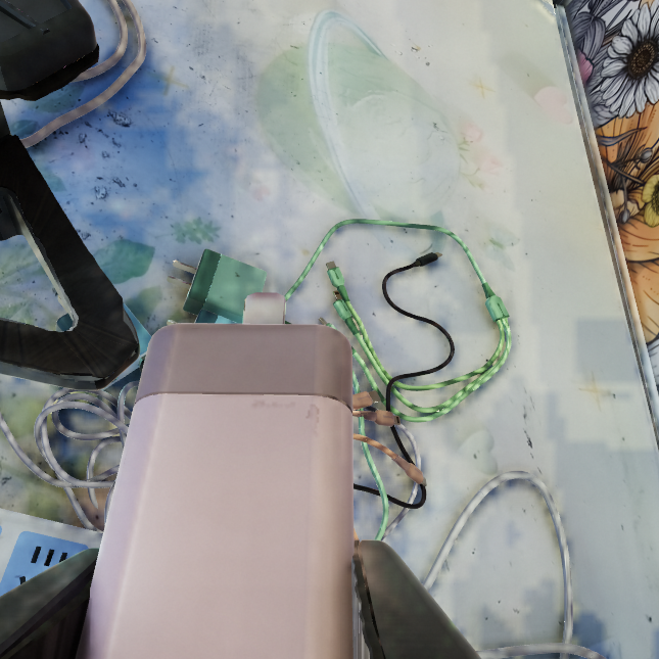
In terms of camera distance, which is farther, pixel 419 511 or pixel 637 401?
pixel 637 401

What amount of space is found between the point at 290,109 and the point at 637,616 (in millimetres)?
473

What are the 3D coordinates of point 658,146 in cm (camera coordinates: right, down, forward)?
(33.0, -18.4, 66.2)

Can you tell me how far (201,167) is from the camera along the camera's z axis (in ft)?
1.621

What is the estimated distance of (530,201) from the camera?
0.623m

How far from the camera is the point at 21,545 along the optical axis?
1.052ft

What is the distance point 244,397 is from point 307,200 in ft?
1.501

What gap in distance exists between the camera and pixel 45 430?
359 millimetres

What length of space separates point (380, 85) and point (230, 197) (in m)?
0.214

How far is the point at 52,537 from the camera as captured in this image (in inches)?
12.87

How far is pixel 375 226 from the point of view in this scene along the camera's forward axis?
53.5 cm

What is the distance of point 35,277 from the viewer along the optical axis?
409 millimetres

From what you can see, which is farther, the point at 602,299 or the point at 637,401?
the point at 602,299

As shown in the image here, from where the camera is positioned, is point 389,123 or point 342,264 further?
point 389,123

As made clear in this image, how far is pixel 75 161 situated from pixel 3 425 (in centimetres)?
19.3

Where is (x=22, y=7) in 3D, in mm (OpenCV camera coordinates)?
(-38, -39, 80)

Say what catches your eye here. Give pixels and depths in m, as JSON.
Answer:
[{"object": "gray charging cable", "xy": [50, 459], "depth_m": 0.355}, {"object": "power strip cord", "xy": [568, 612], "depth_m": 0.447}, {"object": "round socket cord", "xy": [79, 110], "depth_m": 0.458}, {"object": "green charging cable", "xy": [496, 303], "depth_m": 0.532}]

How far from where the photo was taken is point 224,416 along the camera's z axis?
0.073 meters
